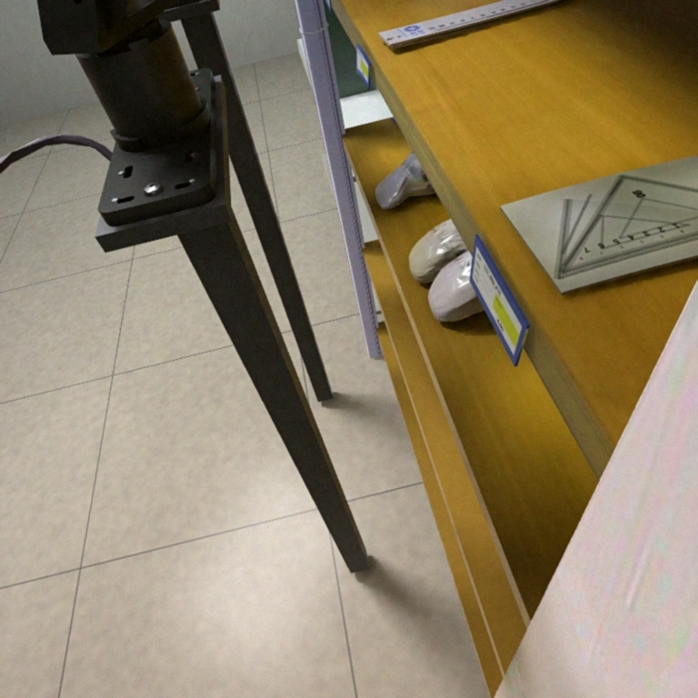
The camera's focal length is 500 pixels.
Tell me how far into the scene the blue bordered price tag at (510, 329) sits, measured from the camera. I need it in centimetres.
25.1 cm
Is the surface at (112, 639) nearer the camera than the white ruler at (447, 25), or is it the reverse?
the white ruler at (447, 25)
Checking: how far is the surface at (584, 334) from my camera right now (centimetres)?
21.7 cm
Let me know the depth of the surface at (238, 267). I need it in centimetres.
43.5 cm
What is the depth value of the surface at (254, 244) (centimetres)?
191.4 cm
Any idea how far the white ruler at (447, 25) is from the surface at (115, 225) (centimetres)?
35.4 cm
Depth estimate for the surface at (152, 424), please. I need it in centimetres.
143.3 cm
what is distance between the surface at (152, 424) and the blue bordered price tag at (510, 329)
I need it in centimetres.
136.5 cm
